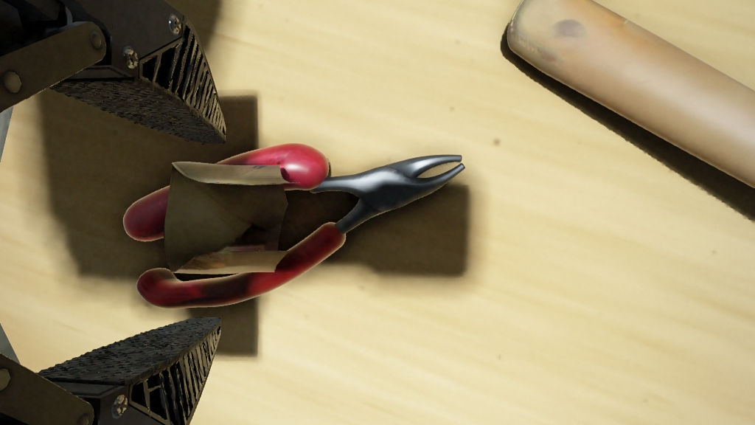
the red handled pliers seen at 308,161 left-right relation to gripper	Right.
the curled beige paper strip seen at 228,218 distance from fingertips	2.0 centimeters.
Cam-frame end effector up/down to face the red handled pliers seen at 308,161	Up.
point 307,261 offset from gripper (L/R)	Right by 2.8 centimeters.
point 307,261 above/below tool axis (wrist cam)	Down by 1.4 centimeters.
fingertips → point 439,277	10.0 centimeters.
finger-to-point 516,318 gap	13.6 centimeters.
